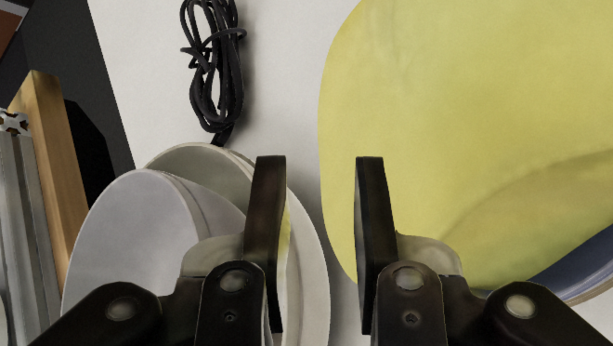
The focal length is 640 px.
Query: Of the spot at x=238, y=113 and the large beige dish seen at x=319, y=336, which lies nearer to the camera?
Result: large beige dish seen at x=319, y=336
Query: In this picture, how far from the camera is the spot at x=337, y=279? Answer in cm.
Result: 40.4
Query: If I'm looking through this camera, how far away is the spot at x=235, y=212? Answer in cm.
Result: 40.0
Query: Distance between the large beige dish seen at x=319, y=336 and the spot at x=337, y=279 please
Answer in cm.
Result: 4.7
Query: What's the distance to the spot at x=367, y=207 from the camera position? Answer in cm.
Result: 13.5
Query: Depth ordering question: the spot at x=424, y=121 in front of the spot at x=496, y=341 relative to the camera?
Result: no
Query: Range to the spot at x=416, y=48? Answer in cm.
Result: 21.8
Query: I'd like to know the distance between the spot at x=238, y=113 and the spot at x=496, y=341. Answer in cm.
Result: 39.4
